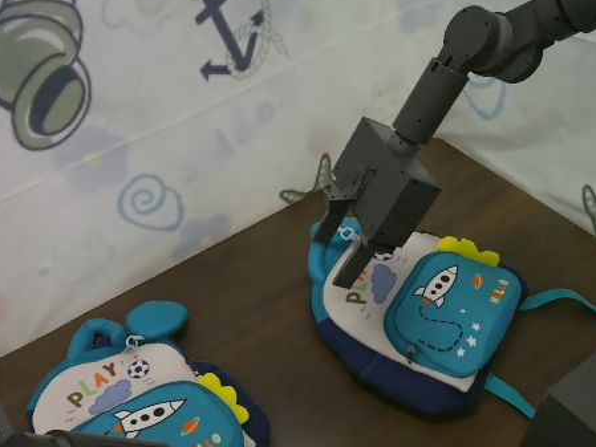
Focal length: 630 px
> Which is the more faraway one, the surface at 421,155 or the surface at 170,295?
The surface at 421,155 is farther.
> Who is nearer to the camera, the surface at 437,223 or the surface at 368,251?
The surface at 368,251 is closer.
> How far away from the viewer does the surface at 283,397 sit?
About 871 millimeters.
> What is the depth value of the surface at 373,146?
Looks like 761 millimeters.
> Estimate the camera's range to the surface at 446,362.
That's 847 millimeters.
